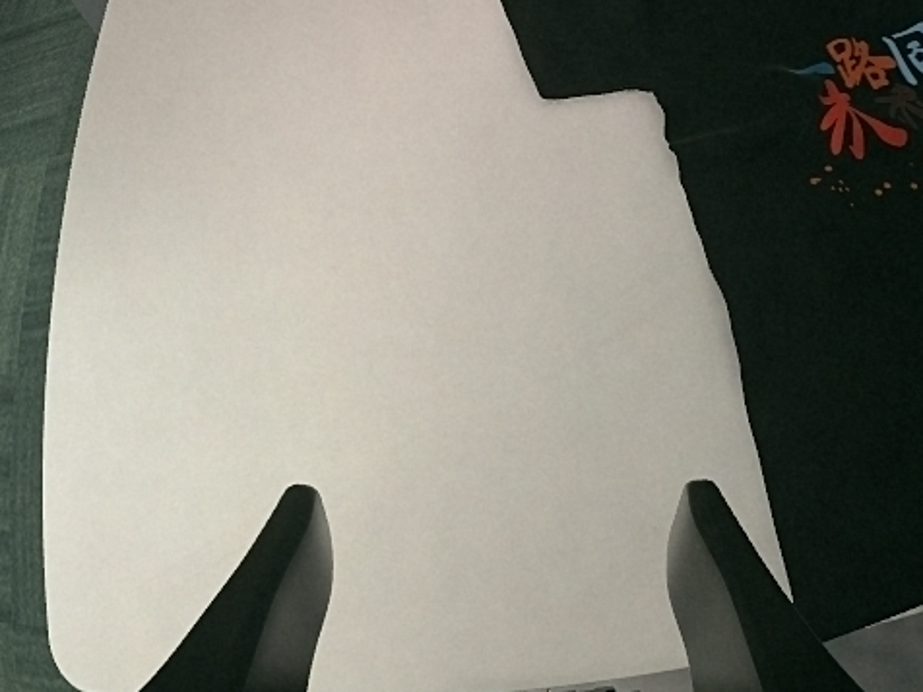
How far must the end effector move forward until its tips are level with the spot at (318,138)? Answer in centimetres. Around 35 cm.
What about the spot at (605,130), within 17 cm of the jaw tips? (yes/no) No.
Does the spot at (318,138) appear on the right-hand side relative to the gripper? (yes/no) No.
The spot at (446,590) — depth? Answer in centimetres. Around 36 cm.
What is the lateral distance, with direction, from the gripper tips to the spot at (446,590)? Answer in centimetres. 3 cm to the left.
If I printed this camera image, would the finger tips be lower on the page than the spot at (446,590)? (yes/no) No.
